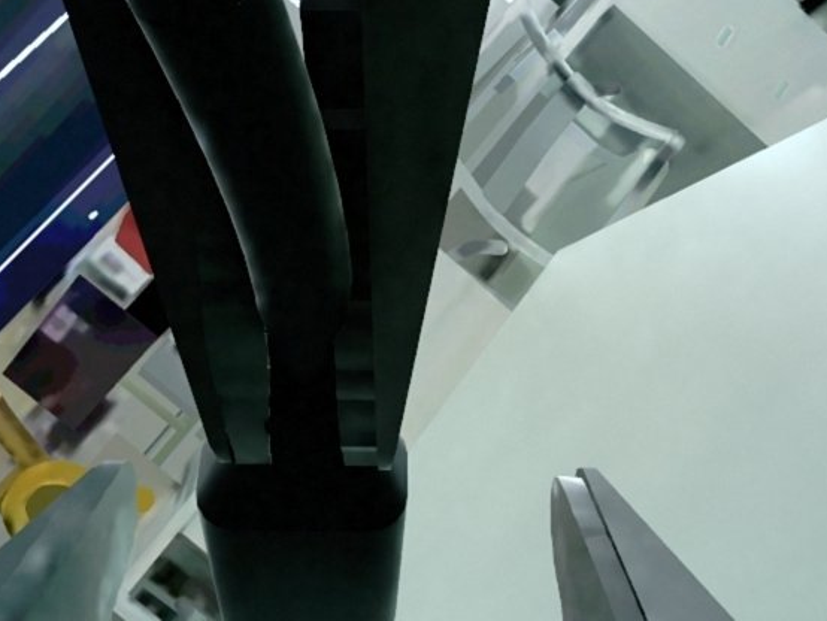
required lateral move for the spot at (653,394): Right.
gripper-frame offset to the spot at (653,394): 4.8in to the right, 7.5in down, 13.4in forward.
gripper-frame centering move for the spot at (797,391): 5.8in to the right, 5.3in down.
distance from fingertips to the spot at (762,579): 10.2in.
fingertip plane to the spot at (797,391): 9.8in.
